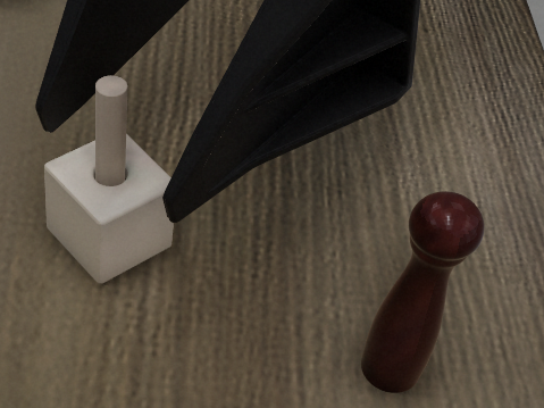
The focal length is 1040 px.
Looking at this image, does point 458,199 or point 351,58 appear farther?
point 351,58

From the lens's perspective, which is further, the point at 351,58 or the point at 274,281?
the point at 274,281

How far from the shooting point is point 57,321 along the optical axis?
11.96 inches

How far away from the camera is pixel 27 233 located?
326mm

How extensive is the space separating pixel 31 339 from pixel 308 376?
0.265 ft

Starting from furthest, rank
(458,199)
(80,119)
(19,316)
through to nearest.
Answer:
(80,119) > (19,316) > (458,199)

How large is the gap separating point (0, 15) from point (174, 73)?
0.244 ft

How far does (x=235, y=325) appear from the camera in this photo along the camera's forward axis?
0.311 meters

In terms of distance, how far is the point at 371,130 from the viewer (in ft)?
1.251

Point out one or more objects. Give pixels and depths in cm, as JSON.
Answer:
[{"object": "wooden dowel", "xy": [106, 108], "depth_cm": 28.5}, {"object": "dark red wooden peg", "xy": [407, 348], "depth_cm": 28.5}]

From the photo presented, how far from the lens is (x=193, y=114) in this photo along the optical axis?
0.375m

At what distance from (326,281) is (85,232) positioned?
0.254ft

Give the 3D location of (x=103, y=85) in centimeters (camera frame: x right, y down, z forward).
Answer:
(-4.6, -3.2, 28.4)

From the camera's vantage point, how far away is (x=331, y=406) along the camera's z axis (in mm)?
296

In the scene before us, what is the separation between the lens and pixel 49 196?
1.031 feet

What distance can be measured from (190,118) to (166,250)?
6.4cm

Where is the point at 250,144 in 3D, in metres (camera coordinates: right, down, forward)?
(-0.006, -0.016, 0.284)

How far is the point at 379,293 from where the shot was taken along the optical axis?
0.327 metres
